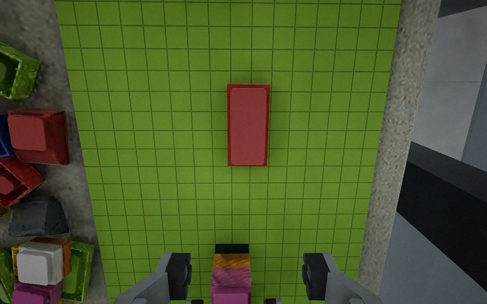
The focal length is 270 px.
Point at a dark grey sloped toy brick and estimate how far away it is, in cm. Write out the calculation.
Pixel: (28, 209)
Opposite edges: (35, 197), (38, 235)
Span in pixels = sqrt((38 - 35)**2 + (235 - 197)**2) = 38 px
True span ~ 3.5 cm
Distance from the camera = focal length * true span / span in pixels = 270 * 3.5 / 38 = 24.9 cm
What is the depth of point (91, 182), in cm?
23.5
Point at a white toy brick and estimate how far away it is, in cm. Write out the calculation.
Pixel: (45, 251)
Opposite edges: (40, 236), (42, 284)
Span in pixels = sqrt((42 - 40)**2 + (284 - 236)**2) = 48 px
True span ~ 4.1 cm
Distance from the camera = focal length * true span / span in pixels = 270 * 4.1 / 48 = 23.1 cm
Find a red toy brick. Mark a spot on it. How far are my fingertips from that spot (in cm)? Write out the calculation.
Where the fingertips would meet: pixel (246, 260), depth ~ 15.2 cm
Red toy brick: pixel (245, 152), depth ~ 20.5 cm
Ahead = object depth - fingertip depth = 20.5 - 15.2 = 5.3 cm
Right of the fingertips ~ 0.0 cm
Down from the fingertips ~ -6.1 cm
Distance = sqrt(ahead**2 + right**2 + down**2) = sqrt(5.3**2 + 0.0**2 + (-6.1)**2) = 8.1 cm
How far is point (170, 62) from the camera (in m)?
0.21
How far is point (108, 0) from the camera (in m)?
0.19
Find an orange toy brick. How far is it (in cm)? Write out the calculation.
Pixel: (234, 263)
Opposite edges: (213, 261), (249, 260)
Span in pixels = sqrt((249 - 213)**2 + (261 - 260)**2) = 36 px
True span ~ 3.2 cm
Distance from the camera = focal length * true span / span in pixels = 270 * 3.2 / 36 = 24.0 cm
